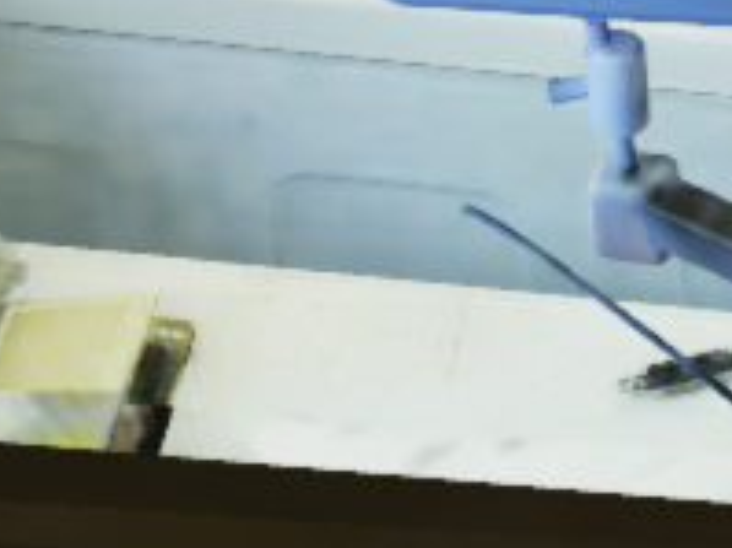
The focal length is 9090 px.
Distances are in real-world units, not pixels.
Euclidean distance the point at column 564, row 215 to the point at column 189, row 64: 0.19 metres.
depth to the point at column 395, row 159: 4.26 metres.
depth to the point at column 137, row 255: 4.19 metres.
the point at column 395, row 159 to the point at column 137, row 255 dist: 0.14 metres.
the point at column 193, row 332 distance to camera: 4.14 metres.
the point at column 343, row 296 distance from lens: 4.15 metres.
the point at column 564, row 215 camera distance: 4.25 metres.
